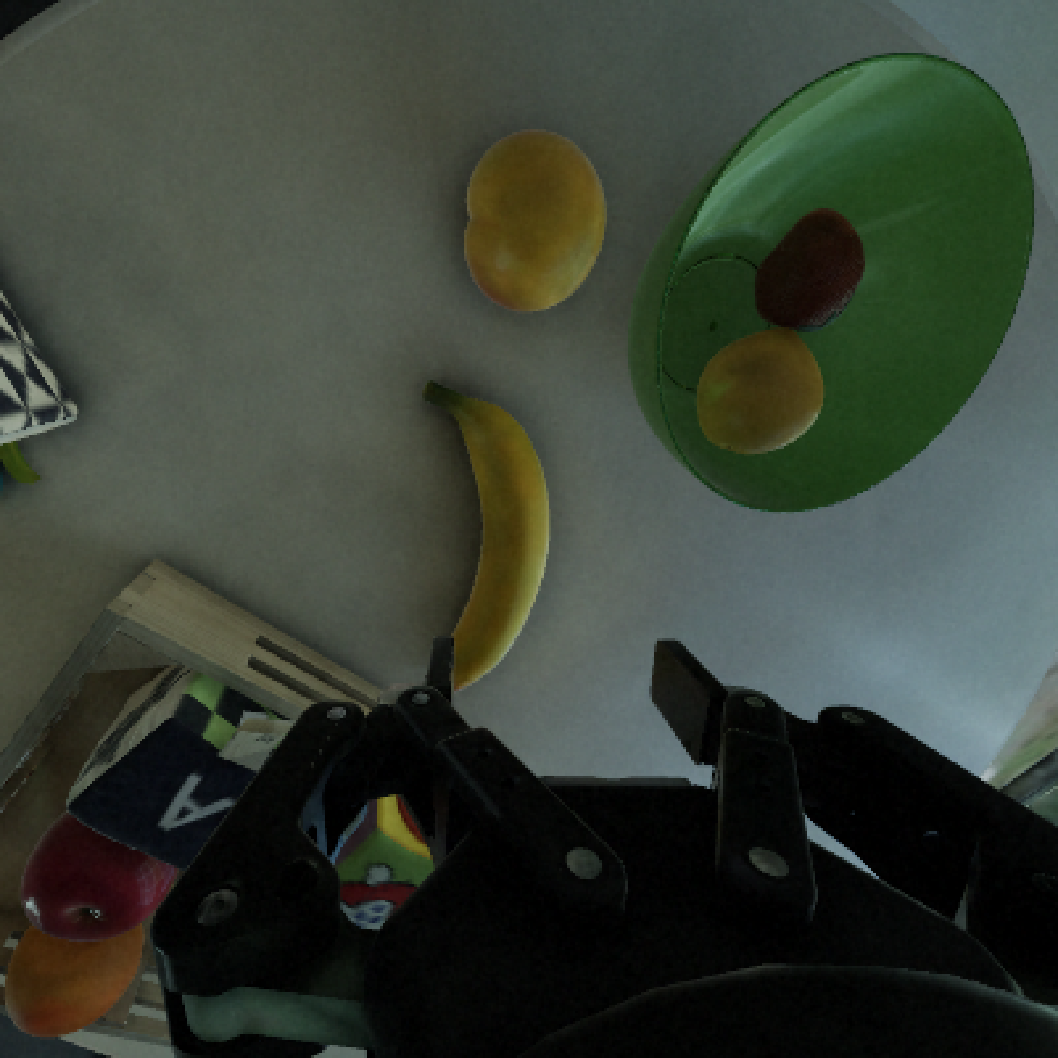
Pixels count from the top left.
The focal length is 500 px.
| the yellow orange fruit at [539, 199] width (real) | 2.1 in |
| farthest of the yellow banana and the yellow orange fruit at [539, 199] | The yellow banana |
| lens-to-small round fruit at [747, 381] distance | 9.2 in |
